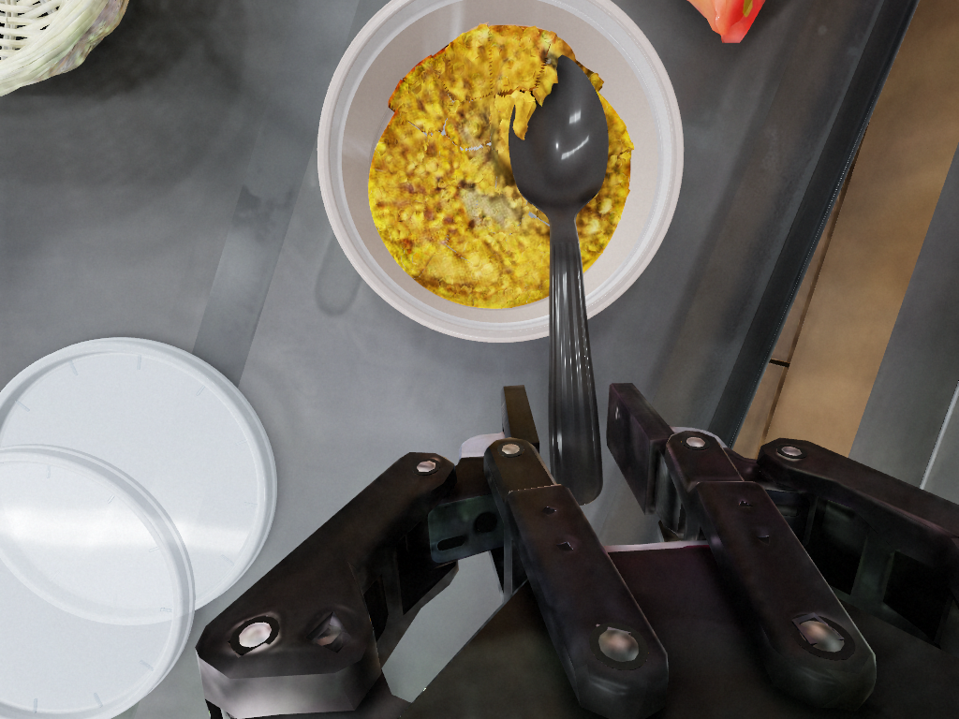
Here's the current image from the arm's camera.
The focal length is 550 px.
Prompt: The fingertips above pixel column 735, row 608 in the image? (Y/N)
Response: Y.

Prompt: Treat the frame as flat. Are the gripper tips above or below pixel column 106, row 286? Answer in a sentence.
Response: In the frame, the gripper tips are below pixel column 106, row 286.

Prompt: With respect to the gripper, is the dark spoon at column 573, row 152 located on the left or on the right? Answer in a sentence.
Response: From the hand's current position, the dark spoon at column 573, row 152 is to the right.

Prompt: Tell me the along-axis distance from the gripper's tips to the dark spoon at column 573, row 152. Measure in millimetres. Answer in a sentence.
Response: For the fingertips to be even with the dark spoon at column 573, row 152, the arm must advance 63 mm.

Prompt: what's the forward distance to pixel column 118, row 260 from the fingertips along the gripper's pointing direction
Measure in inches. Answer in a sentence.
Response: The forward offset of pixel column 118, row 260 from the gripper's fingertips along the gripper's pointing direction is 2.8 in.

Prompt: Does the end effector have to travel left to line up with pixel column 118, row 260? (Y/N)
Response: Y

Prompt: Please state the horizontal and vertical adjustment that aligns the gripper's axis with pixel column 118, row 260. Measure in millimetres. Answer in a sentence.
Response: It's 167 mm to the left and 35 mm up in the gripper's frame.

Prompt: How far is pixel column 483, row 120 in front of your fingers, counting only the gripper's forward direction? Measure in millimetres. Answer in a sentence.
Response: Projected onto the approach axis, the distance from the fingertips to pixel column 483, row 120 comes to 75 mm.

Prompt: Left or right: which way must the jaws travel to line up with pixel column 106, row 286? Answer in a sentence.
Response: From the hand's current position, pixel column 106, row 286 is to the left.

